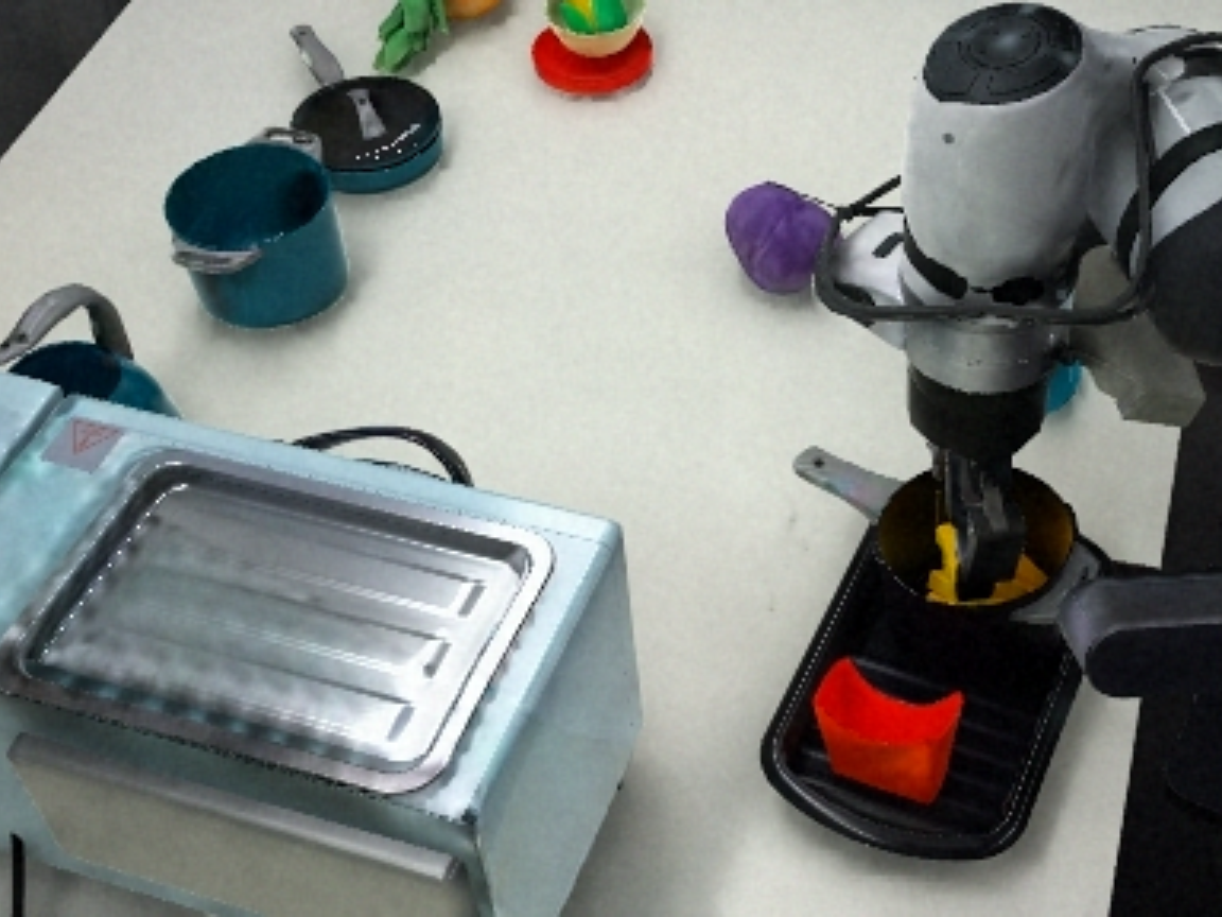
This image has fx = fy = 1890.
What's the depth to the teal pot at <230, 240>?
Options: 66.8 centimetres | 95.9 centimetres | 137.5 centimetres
137.5 centimetres

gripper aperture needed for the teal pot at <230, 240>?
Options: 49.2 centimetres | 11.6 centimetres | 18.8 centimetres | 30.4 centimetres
11.6 centimetres

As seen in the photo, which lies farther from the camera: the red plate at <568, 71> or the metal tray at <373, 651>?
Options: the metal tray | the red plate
the red plate

